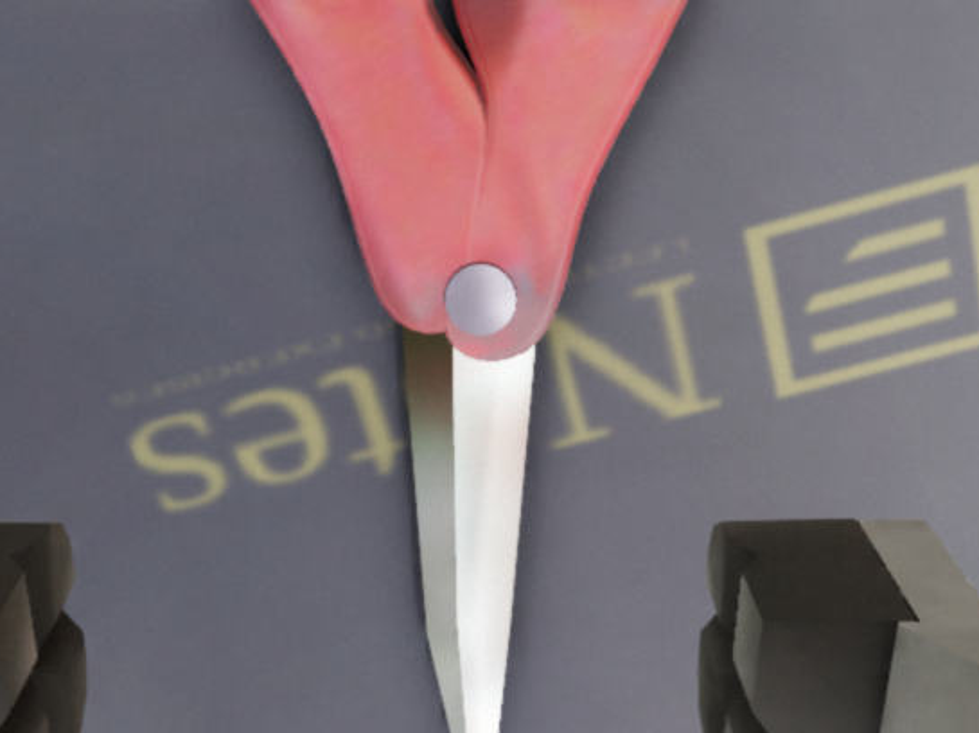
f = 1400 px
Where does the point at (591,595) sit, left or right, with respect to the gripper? right
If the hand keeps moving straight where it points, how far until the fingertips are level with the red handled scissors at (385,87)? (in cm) approx. 9.3 cm
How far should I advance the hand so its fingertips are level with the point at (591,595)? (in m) approx. 0.100 m
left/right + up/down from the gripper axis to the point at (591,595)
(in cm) right by 2.7 cm / down by 5.5 cm
